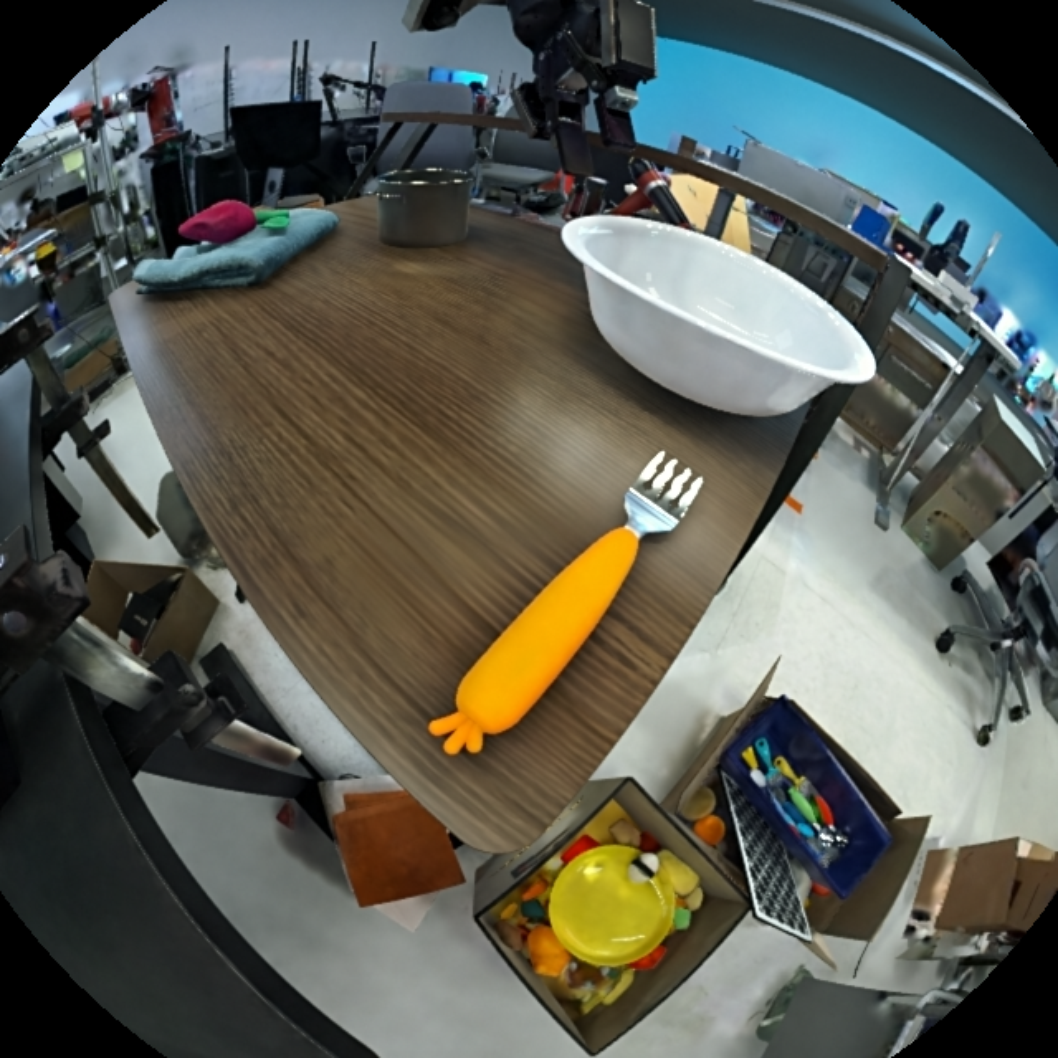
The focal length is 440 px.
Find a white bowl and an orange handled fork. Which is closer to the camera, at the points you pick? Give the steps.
White bowl: at (733, 339), depth: about 15.9 cm
Orange handled fork: at (561, 619), depth: about 13.2 cm
Comparison: 13.2 < 15.9
Closer: orange handled fork
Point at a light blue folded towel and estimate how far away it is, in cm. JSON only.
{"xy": [250, 250], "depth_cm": 26.5}
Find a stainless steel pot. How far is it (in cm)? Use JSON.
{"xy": [407, 215], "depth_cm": 31.7}
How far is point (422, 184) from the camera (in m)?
0.292
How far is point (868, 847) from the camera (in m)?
0.461
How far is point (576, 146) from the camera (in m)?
0.218
